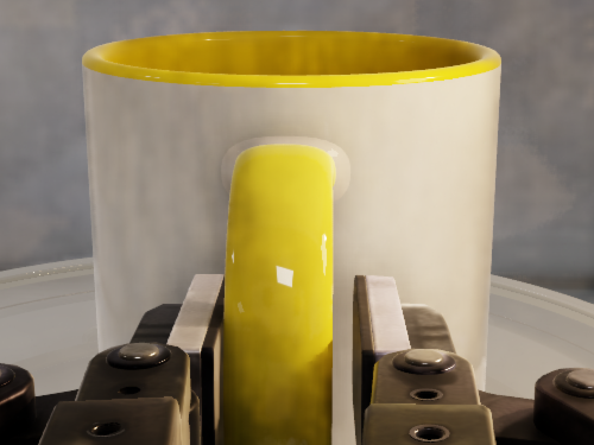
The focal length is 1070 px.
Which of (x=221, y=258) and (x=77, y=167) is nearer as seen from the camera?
(x=221, y=258)

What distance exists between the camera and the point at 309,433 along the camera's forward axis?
0.15 m

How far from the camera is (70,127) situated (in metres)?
0.39

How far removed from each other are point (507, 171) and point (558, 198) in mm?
21

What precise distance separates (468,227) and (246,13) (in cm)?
20.0

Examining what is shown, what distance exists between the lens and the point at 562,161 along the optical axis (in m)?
0.38

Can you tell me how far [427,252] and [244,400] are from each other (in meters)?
0.05

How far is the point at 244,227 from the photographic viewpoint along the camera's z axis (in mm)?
151

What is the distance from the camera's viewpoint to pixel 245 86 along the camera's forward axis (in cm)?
17.2

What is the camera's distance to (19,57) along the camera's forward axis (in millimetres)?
382

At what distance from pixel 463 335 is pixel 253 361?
0.07 m

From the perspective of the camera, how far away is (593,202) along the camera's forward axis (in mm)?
383

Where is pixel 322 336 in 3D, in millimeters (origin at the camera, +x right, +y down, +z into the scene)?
(4, 16, 147)

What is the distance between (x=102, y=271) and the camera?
0.20 m

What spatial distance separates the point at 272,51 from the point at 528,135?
15.9cm

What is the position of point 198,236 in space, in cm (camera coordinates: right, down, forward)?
(-1.7, 0.2, 18.1)

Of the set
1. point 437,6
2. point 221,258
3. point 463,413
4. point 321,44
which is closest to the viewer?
point 463,413

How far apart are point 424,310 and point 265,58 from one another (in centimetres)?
10.0

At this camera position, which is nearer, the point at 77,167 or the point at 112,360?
the point at 112,360

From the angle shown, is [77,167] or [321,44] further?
[77,167]

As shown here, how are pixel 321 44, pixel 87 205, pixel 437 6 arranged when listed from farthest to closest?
1. pixel 87 205
2. pixel 437 6
3. pixel 321 44

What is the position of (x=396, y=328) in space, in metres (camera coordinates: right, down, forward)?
(0.014, 0.014, 0.145)

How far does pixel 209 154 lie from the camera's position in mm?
176
